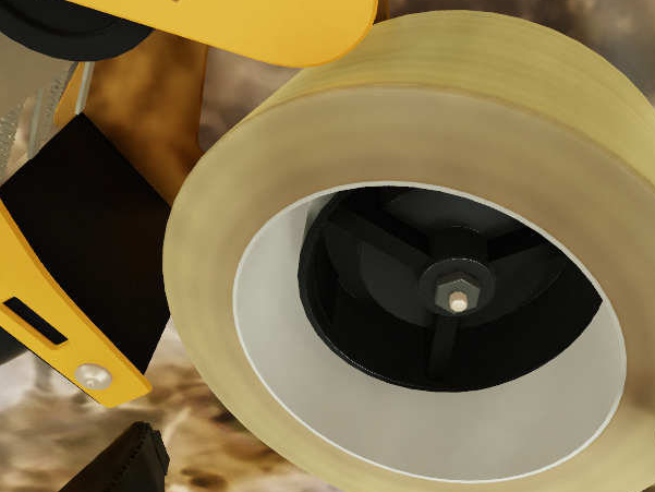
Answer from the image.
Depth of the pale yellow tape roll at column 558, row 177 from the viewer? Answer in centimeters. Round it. It's roughly 8 cm from the lens.
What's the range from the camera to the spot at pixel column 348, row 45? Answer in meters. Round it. Maybe 0.09 m.
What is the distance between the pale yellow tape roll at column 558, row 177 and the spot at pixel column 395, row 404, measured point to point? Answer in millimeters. Around 87 mm, point to point.
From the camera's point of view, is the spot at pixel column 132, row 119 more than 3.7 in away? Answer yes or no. Yes.
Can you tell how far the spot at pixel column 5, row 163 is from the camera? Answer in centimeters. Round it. Approximately 14 cm.
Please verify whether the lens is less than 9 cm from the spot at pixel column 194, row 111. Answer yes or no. No.
